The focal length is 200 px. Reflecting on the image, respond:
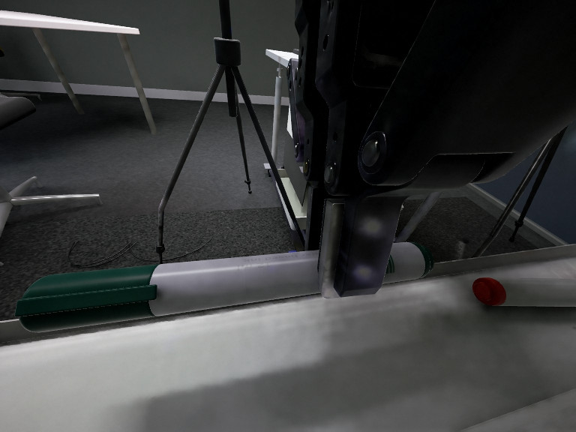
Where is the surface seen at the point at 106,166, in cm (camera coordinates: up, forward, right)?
(34.7, 139.0, -126.2)

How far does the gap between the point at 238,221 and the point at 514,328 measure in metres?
1.069

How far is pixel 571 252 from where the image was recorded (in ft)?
0.583

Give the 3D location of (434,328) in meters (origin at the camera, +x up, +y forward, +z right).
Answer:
(-0.068, 0.120, 0.088)

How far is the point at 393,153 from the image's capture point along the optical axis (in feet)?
0.109

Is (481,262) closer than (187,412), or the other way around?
(187,412)

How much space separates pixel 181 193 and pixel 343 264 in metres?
1.371

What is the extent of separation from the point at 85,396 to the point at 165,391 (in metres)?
0.032

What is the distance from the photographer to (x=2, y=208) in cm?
87.0

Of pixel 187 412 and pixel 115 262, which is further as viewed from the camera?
pixel 115 262

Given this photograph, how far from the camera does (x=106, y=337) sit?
0.100 meters

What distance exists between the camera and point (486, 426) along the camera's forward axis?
8.4cm

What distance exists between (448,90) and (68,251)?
1.303 m

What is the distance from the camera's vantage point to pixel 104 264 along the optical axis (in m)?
0.842

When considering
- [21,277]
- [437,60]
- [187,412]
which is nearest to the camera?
[437,60]

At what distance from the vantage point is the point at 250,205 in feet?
4.022

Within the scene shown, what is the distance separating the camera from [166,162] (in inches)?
59.20
